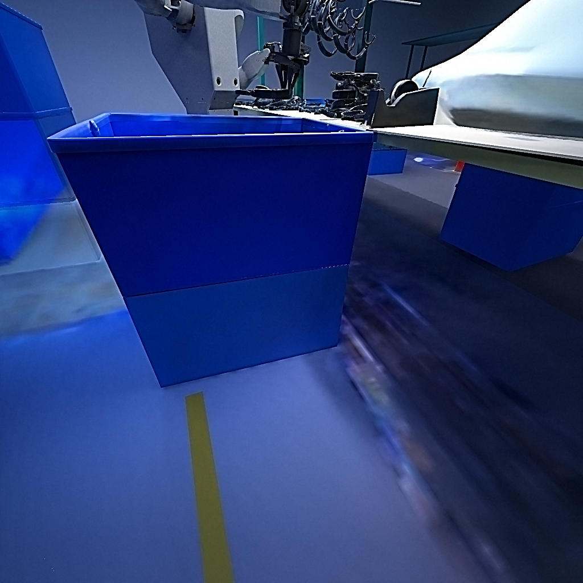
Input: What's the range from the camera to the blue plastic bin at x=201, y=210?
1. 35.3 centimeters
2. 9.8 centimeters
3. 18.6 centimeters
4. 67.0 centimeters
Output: 4.
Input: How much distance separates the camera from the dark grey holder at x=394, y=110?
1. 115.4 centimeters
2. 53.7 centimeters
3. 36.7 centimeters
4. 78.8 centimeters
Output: 4.
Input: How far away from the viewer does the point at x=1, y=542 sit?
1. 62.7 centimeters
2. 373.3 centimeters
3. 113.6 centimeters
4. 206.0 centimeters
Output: 1.
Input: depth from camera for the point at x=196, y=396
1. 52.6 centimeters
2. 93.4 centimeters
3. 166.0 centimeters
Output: 2.
